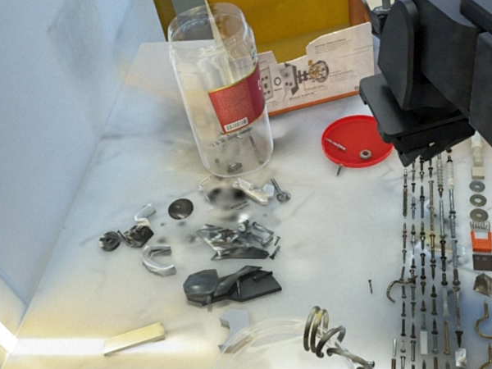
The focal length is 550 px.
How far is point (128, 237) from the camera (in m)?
0.776
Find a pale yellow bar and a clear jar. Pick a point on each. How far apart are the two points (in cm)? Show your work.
Pale yellow bar: pixel (143, 334), depth ≈ 66.3 cm
Clear jar: pixel (223, 77), depth ≈ 68.3 cm
Offset across the image ≈ 32.8 cm
Depth offset = 68.3 - 66.3 = 2.0 cm
Straight-line distance = √(offset across the image² + depth offset²) = √(32.8² + 2.0²) = 32.9 cm
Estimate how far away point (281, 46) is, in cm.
101.7
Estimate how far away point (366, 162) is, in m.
0.770
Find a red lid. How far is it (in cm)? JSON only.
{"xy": [350, 134], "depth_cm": 82.7}
